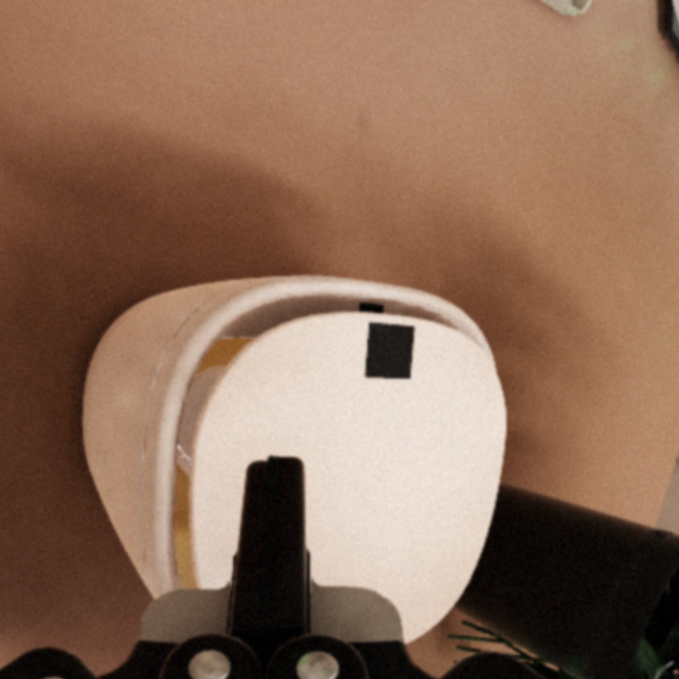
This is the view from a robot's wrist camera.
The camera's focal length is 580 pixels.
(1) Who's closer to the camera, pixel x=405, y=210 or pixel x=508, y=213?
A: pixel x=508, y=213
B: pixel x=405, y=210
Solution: B
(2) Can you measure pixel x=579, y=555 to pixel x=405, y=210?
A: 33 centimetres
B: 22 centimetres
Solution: B
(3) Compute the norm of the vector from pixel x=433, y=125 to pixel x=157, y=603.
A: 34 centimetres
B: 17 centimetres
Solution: A
